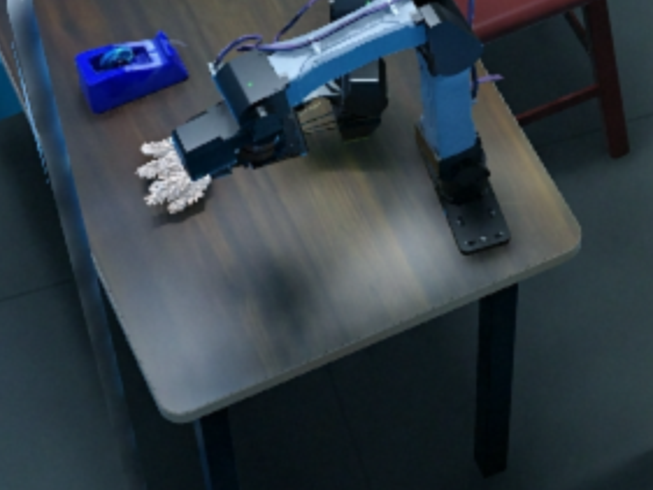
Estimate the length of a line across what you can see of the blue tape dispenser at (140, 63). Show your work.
True span ≈ 13.7 cm
Opposite edges: (81, 87), (176, 50)
Span in the image = √((176 − 81)² + (87 − 50)²) = 102 px
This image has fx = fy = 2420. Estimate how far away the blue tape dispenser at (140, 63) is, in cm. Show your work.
Depth = focal length × true span ÷ span in the image = 2420 × 13.7 ÷ 102 = 325.0 cm
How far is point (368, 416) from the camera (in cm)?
384.2
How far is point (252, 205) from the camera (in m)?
3.201
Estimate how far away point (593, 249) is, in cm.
398.5
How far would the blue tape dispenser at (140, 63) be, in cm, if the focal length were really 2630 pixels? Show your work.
Depth = focal length × true span ÷ span in the image = 2630 × 13.7 ÷ 102 = 353.2 cm
